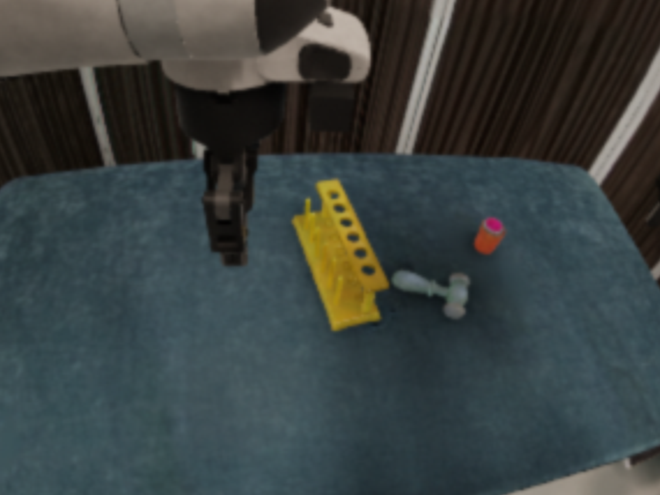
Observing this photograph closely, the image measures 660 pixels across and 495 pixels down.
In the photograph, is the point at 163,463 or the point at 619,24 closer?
the point at 163,463

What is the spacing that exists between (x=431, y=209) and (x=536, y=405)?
0.422 metres

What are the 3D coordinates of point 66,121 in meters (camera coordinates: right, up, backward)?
(-0.718, 0.354, -1.095)

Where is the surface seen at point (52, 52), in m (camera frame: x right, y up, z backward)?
(-0.101, 0.073, -0.138)

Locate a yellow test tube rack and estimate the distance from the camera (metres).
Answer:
(348, 304), 0.704 metres

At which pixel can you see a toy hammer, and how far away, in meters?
(418, 283), 0.727 meters

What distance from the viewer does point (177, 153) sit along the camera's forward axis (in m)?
1.031

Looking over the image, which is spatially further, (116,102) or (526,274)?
(116,102)

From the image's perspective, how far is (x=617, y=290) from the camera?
0.801 m

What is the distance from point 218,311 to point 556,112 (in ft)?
2.892

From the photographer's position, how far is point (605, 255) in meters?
0.861

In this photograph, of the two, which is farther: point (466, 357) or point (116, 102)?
point (116, 102)

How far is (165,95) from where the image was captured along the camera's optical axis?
926 millimetres

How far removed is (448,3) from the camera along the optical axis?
876 millimetres

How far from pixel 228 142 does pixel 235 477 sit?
43.7 centimetres

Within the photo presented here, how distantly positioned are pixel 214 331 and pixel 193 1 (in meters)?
0.593

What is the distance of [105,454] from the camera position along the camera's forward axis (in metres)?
0.529

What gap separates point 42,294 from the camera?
26.76 inches

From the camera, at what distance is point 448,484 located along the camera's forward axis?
543 millimetres
